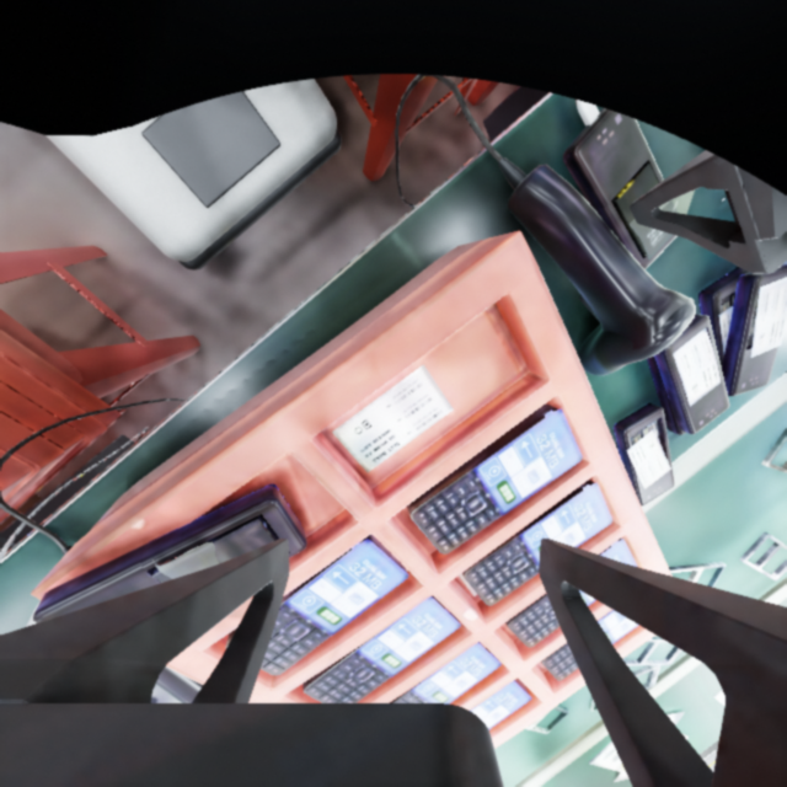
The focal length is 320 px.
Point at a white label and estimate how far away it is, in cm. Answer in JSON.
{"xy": [401, 424], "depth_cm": 18.7}
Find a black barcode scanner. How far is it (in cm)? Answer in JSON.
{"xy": [621, 300], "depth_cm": 20.6}
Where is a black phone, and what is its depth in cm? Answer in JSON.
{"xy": [355, 684], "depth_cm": 23.0}
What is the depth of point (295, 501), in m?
0.188
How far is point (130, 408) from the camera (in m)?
0.915
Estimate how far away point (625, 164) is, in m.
0.220
